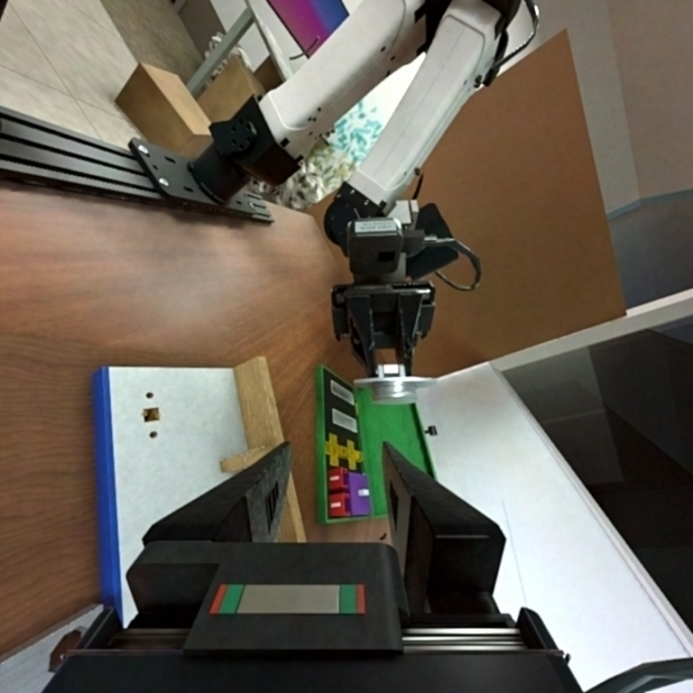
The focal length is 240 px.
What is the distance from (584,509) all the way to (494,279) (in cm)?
67.3

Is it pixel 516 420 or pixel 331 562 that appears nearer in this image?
pixel 331 562

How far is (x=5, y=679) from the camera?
0.350 feet

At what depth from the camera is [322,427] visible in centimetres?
42.7

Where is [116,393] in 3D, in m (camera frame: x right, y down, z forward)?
(-0.183, 0.038, 0.191)

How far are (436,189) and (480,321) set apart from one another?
0.480 meters

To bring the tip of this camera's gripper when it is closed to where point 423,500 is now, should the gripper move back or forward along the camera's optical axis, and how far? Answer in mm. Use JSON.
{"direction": "back", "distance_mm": 64}

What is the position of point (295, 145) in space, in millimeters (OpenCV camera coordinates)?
(-68, -269, 320)

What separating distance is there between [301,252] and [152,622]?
0.702 meters

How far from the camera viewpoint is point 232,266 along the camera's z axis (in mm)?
399

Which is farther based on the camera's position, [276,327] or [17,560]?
[276,327]

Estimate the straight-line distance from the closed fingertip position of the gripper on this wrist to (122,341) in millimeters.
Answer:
232

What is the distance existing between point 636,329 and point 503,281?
0.452m

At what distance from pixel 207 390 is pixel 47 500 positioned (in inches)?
4.85

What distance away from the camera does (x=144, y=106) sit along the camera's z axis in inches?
48.19

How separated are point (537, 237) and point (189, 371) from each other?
100.6cm

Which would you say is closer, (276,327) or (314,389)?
(276,327)

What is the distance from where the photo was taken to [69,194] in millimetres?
232

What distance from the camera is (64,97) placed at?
1.013 meters

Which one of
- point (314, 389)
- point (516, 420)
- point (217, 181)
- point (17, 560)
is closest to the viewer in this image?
point (17, 560)

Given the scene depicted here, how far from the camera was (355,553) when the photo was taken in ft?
0.205

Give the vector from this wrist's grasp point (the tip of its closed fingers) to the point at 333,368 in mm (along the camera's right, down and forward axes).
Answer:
(-26, -12, 433)

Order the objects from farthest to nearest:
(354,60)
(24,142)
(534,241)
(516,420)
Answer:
1. (534,241)
2. (516,420)
3. (354,60)
4. (24,142)

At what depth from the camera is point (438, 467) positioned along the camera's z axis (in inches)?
24.89

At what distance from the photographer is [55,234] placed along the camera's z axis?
0.695 feet

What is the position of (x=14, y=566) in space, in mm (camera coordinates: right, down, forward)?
(-191, 126, 137)

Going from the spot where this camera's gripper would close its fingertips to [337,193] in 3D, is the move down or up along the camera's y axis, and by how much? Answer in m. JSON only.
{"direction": "up", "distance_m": 0.249}
